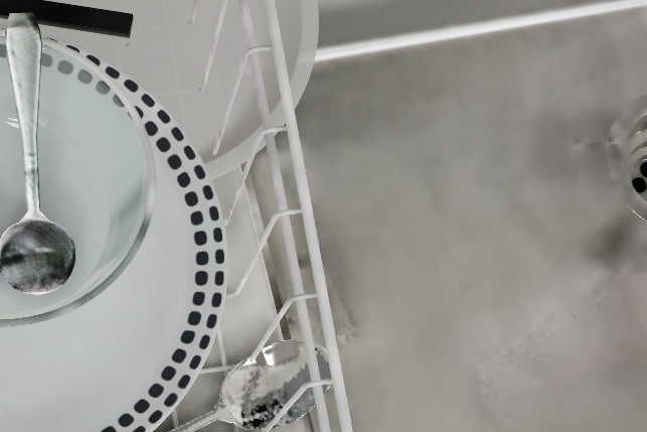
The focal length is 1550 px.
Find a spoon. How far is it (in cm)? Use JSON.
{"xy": [40, 233], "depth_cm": 83.9}
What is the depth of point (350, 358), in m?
1.10
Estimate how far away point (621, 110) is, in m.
1.20
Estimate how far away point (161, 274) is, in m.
0.86
